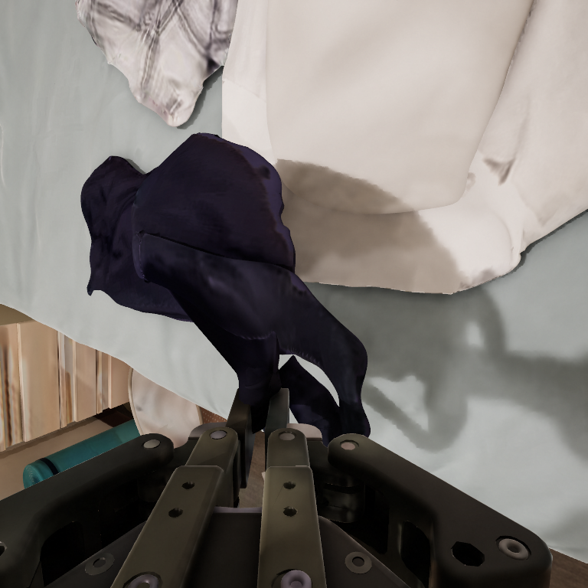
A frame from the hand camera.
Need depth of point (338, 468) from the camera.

About 11.5 cm.

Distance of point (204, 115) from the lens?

About 43.9 cm.

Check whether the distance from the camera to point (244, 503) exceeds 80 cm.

Yes.

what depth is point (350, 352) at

About 15.8 cm.

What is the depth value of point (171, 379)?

About 54.3 cm.

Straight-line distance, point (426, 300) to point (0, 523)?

About 29.5 cm.

